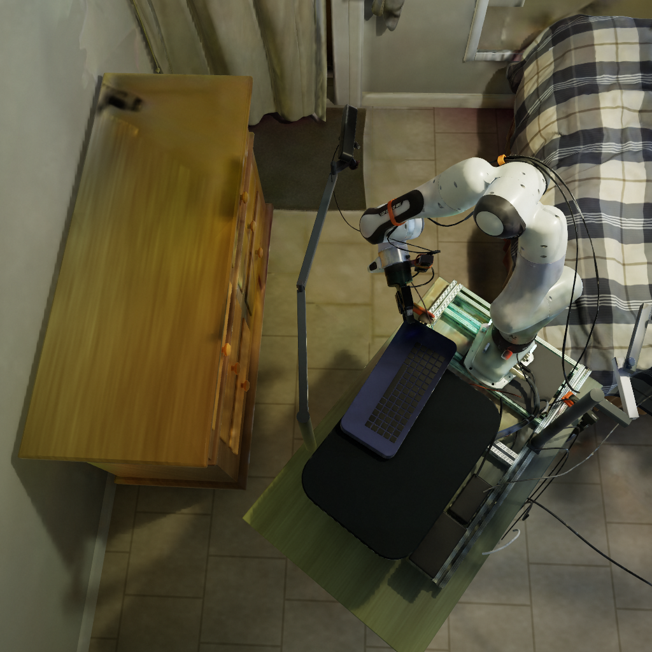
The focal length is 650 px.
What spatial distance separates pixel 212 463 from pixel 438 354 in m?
0.802

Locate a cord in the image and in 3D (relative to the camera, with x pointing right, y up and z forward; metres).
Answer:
(537, 398), at (0.610, -0.209, 1.867)

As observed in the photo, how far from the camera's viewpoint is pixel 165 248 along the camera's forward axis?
6.698ft

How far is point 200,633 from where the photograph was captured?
95.28 inches

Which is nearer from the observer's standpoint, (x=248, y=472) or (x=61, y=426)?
(x=61, y=426)

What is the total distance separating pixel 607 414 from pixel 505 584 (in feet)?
4.242

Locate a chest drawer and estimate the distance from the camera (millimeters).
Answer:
(240, 380), 2473 millimeters

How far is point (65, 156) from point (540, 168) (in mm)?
1495

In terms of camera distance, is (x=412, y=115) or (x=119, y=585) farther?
(x=412, y=115)

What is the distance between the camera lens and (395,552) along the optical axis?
1.634 meters

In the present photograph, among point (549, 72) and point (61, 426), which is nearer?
point (61, 426)

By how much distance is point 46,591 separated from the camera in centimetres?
208.2

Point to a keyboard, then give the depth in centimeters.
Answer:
[422, 364], 179.0 centimeters

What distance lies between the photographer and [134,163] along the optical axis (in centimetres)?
216.0

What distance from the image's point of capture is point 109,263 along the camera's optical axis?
2.027 metres

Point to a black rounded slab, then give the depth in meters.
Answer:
[453,416], 1.760 meters

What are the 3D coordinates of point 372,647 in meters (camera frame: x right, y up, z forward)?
(0.173, -1.187, 2.382)

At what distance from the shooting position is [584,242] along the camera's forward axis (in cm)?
218.9

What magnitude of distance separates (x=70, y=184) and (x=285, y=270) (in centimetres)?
107.2

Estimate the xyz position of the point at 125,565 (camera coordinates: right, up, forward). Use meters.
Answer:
(-0.784, -0.933, 2.519)

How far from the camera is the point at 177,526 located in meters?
2.566
